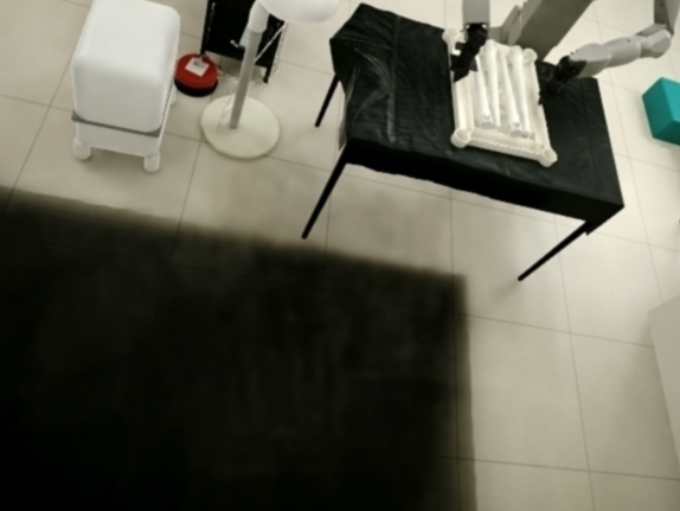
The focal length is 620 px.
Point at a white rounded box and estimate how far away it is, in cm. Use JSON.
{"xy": [119, 38], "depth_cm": 213.8}
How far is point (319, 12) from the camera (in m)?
2.149
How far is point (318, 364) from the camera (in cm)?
237.8
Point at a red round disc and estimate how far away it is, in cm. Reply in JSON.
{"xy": [197, 71], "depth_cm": 276.3}
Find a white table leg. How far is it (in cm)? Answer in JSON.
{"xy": [492, 51], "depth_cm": 241.7}
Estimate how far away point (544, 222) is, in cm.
319.9
